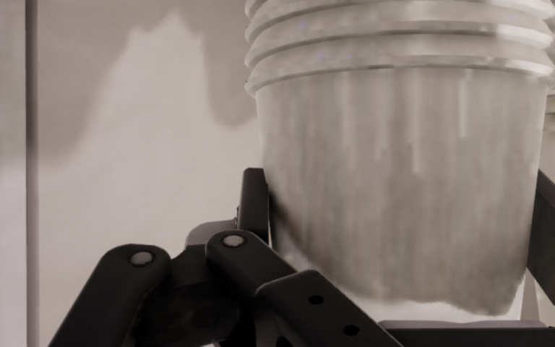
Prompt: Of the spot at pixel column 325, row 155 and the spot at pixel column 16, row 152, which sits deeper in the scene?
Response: spot at pixel column 16, row 152

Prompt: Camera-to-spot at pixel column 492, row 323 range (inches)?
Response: 3.9

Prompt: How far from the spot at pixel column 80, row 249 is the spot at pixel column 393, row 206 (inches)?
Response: 4.3

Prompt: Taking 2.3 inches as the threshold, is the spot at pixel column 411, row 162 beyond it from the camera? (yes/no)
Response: Yes.

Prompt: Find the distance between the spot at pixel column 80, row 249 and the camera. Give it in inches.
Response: 7.3

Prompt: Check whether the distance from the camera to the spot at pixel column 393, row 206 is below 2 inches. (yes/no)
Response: No.

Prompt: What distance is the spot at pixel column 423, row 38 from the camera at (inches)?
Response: 4.7

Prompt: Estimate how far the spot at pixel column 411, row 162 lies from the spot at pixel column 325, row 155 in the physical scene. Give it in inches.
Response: 0.7

